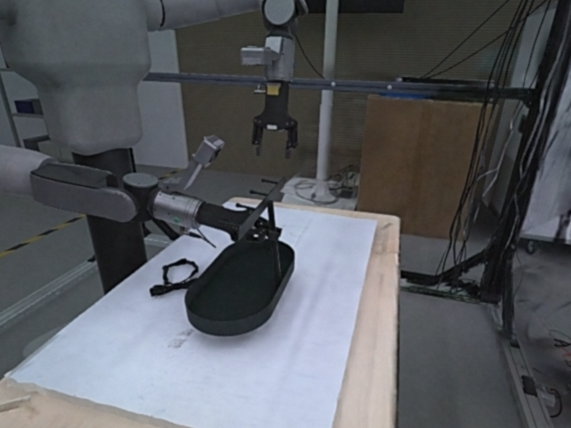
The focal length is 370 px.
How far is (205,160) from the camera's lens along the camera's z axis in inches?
23.96

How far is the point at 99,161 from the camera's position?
2.935 ft

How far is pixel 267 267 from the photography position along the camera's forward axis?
0.781 meters

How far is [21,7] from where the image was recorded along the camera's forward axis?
699mm

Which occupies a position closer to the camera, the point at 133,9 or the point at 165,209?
the point at 165,209

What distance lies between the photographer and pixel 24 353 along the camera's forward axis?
114.7 cm

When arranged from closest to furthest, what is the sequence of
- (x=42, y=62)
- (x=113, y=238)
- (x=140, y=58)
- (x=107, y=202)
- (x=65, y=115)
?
1. (x=107, y=202)
2. (x=42, y=62)
3. (x=65, y=115)
4. (x=140, y=58)
5. (x=113, y=238)

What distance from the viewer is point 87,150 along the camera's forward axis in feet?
2.798

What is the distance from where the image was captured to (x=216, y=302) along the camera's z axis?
2.201 ft

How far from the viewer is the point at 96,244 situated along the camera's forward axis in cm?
98.6

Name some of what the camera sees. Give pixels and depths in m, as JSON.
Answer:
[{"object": "black bow tie", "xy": [154, 290], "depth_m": 0.762}, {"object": "black stand", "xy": [253, 300], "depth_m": 0.677}]

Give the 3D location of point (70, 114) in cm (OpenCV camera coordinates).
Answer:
(-46.1, -21.1, 81.1)

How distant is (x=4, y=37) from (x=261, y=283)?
2.345 ft

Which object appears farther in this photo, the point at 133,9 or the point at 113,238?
the point at 113,238

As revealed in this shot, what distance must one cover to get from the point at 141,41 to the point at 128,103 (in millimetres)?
142

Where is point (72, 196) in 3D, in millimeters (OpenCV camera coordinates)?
(-361, -27, 637)

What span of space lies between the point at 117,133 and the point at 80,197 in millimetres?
304

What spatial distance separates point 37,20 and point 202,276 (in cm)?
56.3
